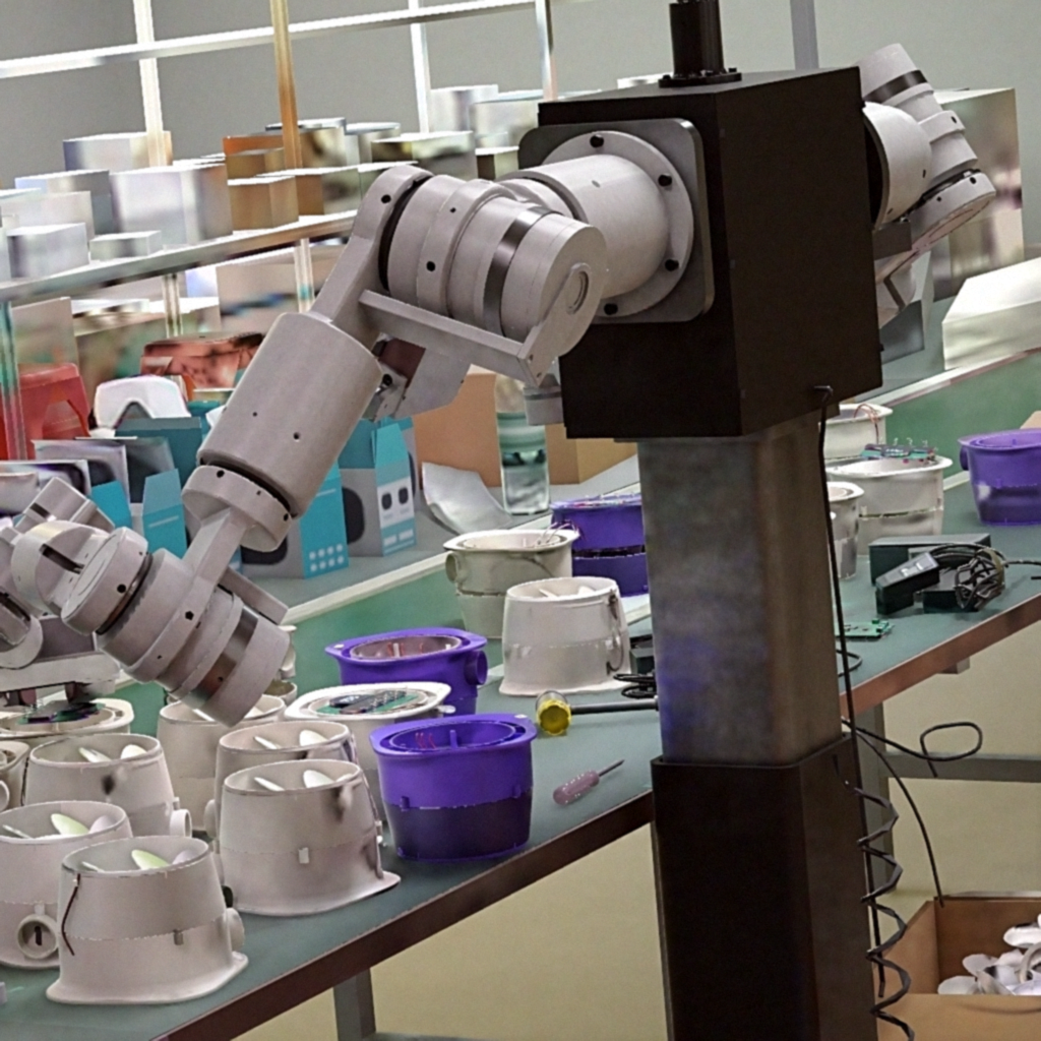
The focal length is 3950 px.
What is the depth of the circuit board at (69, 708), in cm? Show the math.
Real size: about 7.7 cm
Edges: (21, 711), (103, 706)
Size in the image = sqrt((103 - 21)^2 + (711 - 706)^2) = 82 px
Depth = focal length * real size / size in the image = 3950 * 7.7 / 82 = 370.9 cm
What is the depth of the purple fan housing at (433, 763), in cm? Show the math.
Real size: about 13.0 cm
Edges: (378, 769), (531, 753)
Size in the image = sqrt((531 - 378)^2 + (769 - 753)^2) = 154 px
Depth = focal length * real size / size in the image = 3950 * 13.0 / 154 = 333.4 cm
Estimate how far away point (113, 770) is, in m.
3.363
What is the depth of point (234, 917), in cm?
304.7
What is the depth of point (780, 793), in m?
3.348
